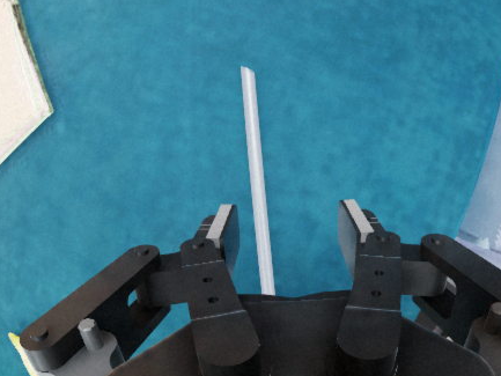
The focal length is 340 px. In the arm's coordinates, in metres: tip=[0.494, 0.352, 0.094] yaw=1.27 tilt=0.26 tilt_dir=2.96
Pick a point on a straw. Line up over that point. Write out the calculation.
Straw: pixel (251, 142)
Spot straight below the gripper: (290, 199)
Error right in the image ≈ -0.028 m
Error up in the image ≈ 0.045 m
Image right, in the arm's axes = (cos(yaw), sin(yaw)) = (cos(1.27), sin(1.27)) = (0.296, 0.955)
Image up, in the arm's axes = (-sin(yaw), cos(yaw)) = (-0.955, 0.296)
Move = error right × image right + error up × image up = -0.028 × (0.296, 0.955) + 0.045 × (-0.955, 0.296) = (-0.051, -0.013) m
Target = tip + move = (0.494, 0.352) + (-0.051, -0.013) = (0.443, 0.339) m
Length of the move = √((-0.051)² + (-0.013)²) = 0.053 m
Lined up before moving (within 0.02 m)? 0.053 ≥ 0.02, so no
